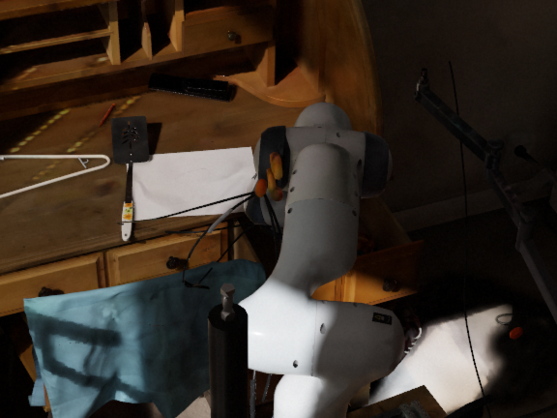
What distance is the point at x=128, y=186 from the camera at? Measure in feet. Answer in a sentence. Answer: The z-distance from the camera to the point at x=128, y=186 is 8.5 ft.
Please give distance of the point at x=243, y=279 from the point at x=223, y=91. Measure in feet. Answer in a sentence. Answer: The vector from the point at x=243, y=279 to the point at x=223, y=91 has a length of 1.9 ft.
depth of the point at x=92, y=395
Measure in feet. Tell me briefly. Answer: The point at x=92, y=395 is at a depth of 7.9 ft.
